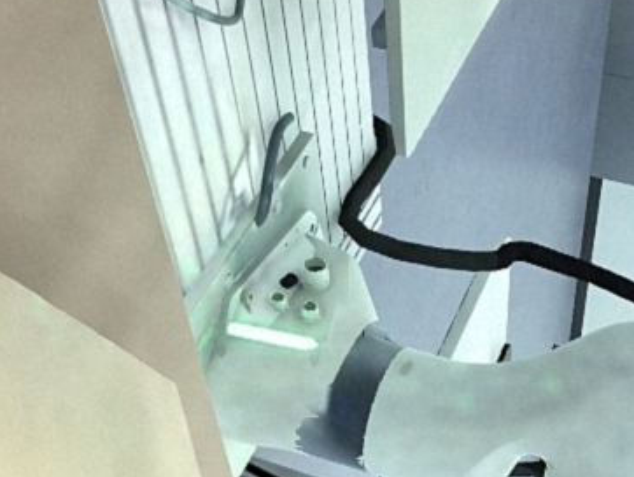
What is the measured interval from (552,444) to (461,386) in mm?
85

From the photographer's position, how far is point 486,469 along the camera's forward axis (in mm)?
865

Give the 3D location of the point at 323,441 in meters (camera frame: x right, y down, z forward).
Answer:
(0.005, 0.164, 0.916)

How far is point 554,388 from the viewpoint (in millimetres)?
837

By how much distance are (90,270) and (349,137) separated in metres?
0.679

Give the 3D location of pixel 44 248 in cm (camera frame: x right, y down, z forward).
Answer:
(-10.5, 0.4, 44.2)

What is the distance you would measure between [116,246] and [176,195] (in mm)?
352

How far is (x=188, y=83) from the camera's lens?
0.819m

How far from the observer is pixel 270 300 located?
0.945 meters

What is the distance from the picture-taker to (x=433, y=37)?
1344 mm

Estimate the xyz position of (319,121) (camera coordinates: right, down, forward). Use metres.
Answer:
(0.002, -0.107, 1.056)

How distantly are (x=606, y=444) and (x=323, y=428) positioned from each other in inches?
8.90

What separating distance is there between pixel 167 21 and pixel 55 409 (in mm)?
462

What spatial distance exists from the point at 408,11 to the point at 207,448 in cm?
72.3

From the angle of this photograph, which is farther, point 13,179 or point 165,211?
point 165,211

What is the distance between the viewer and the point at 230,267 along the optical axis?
3.030ft

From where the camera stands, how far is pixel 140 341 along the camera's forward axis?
53.3 centimetres

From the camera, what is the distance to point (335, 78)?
1064mm

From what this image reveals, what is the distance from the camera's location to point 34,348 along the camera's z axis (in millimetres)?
359

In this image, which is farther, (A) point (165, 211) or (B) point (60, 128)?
(A) point (165, 211)
